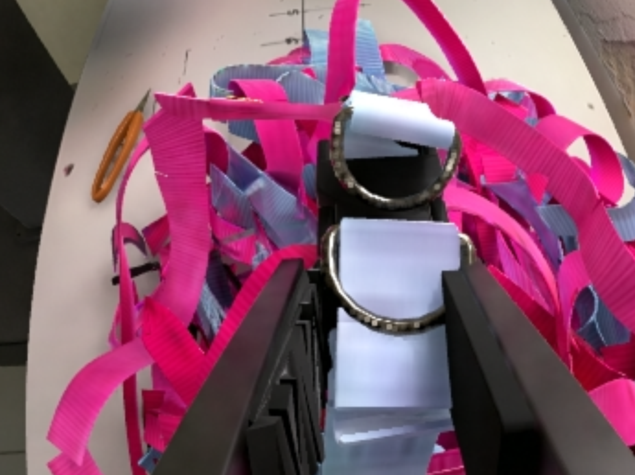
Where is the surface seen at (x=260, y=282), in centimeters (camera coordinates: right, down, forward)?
(-1.7, 1.3, 14.4)

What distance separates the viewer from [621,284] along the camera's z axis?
12.7 centimetres

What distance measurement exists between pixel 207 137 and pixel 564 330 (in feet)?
0.606

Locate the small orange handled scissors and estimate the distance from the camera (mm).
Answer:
(133, 129), 359 mm

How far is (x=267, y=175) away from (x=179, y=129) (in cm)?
7.8

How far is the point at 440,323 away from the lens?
7.2 centimetres

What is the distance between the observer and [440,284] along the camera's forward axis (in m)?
0.075

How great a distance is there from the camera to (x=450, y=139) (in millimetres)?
88

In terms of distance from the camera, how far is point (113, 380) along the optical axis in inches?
6.71

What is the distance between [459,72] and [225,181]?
0.121 metres

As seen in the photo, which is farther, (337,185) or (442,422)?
(337,185)

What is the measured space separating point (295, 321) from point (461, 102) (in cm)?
16.2

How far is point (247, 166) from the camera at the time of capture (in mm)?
234

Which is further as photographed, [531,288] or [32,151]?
[32,151]

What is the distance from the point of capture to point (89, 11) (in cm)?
126.0

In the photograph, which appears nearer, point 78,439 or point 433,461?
point 433,461

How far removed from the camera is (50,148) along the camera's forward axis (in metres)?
0.608

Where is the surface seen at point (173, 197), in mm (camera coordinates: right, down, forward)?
(-57, -16, 191)
